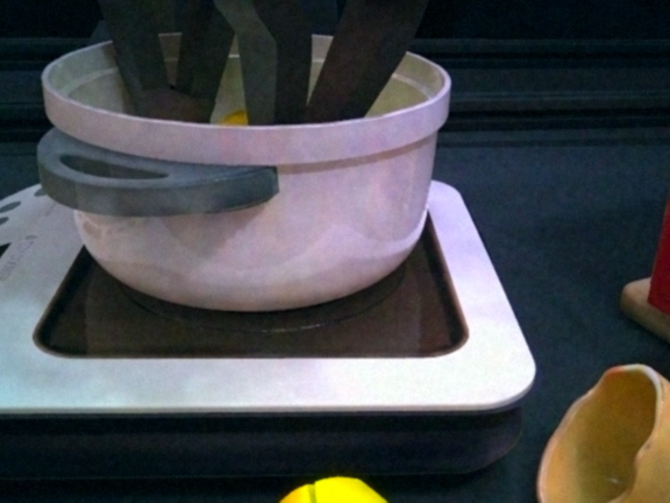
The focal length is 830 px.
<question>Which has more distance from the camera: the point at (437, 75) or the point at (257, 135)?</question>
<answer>The point at (437, 75)</answer>
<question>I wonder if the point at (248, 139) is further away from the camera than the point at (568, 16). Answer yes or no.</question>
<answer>No</answer>
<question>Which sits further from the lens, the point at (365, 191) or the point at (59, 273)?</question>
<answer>The point at (59, 273)</answer>
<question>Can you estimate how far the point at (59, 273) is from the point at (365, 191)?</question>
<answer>0.099 meters</answer>
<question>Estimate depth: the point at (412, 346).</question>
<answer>0.215 meters</answer>
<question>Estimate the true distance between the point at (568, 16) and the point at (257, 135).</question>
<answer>0.560 meters</answer>
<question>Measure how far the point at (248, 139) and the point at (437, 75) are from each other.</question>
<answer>0.083 meters</answer>
